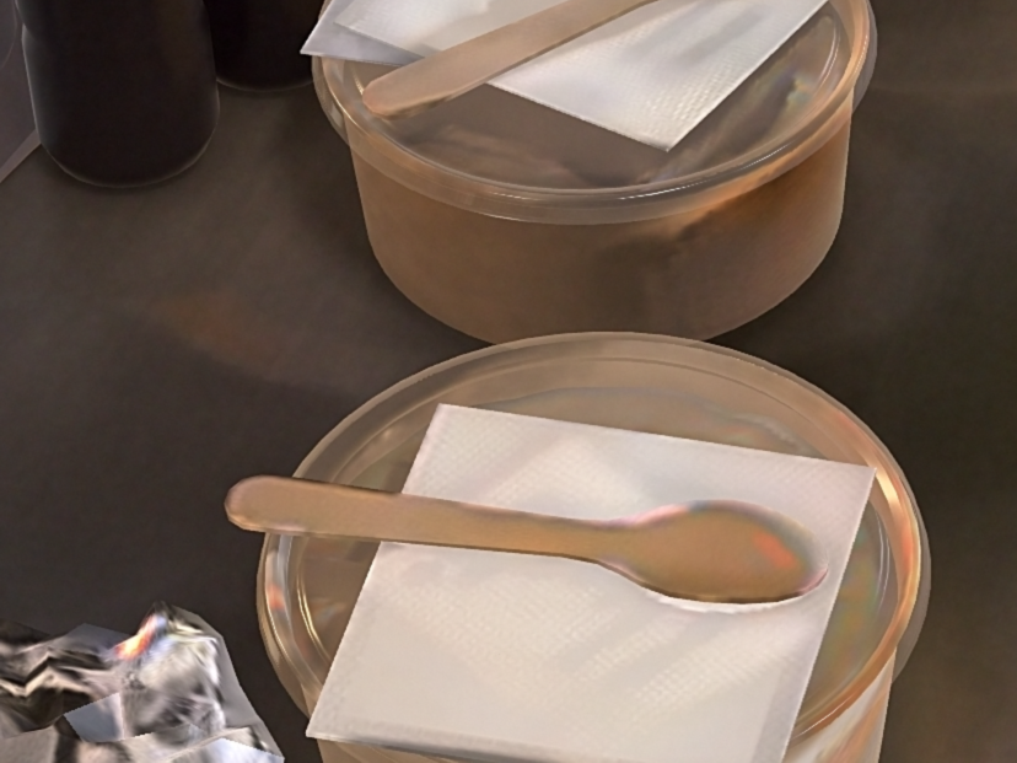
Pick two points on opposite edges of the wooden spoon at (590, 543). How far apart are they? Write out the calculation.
Physical span ≈ 13.1 cm
Endpoints: (237, 524), (827, 557)
Span in pixels = √((827 - 237)² + (557 - 524)²) = 591 px
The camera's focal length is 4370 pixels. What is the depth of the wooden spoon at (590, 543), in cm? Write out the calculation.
Depth = focal length × physical span / span in pixels = 4370 × 13.1 / 591 = 96.9 cm
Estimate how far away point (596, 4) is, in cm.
110.8
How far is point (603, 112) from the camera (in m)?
1.077
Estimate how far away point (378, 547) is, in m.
0.962
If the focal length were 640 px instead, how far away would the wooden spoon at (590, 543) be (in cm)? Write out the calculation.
Depth = focal length × physical span / span in pixels = 640 × 13.1 / 591 = 14.2 cm
